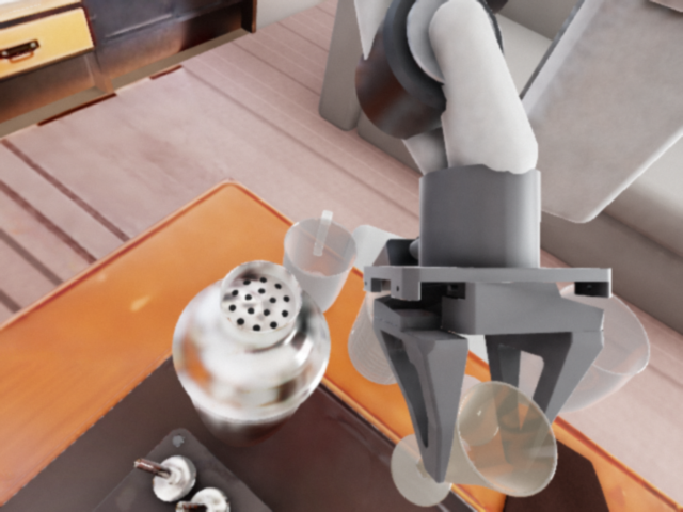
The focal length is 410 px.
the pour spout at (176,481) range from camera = 0.268 m
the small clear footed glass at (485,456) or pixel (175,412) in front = the small clear footed glass at (485,456)
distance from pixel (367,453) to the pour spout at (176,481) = 0.175 m
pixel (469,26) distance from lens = 0.157 m
